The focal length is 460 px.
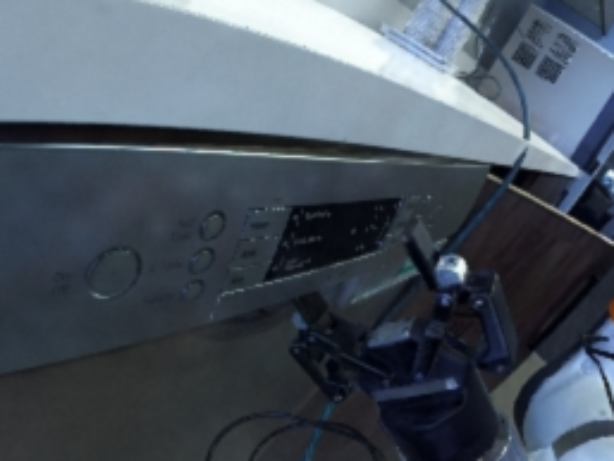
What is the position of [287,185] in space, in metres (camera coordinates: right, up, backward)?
(-0.008, 0.020, -0.205)

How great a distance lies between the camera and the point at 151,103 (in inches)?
5.10

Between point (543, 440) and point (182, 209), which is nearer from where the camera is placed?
point (182, 209)

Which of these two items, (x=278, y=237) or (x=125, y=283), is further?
(x=278, y=237)

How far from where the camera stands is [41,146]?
4.52 inches

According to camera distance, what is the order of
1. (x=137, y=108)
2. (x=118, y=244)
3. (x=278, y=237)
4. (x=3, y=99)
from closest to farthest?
(x=3, y=99)
(x=137, y=108)
(x=118, y=244)
(x=278, y=237)

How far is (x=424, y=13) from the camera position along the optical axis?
3.429 ft

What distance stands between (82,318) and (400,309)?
54.0 cm

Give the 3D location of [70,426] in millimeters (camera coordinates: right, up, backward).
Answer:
(-133, -109, -221)

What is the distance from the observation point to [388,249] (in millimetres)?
343

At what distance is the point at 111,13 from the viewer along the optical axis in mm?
100

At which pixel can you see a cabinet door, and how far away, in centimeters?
[603,1], 133.6 centimeters

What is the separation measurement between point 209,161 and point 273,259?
0.079 meters

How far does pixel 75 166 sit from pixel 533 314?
806 millimetres

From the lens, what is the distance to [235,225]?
19.2cm

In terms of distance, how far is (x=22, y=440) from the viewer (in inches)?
7.70

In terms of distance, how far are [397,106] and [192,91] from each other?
0.131 meters

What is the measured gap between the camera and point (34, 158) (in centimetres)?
11.4
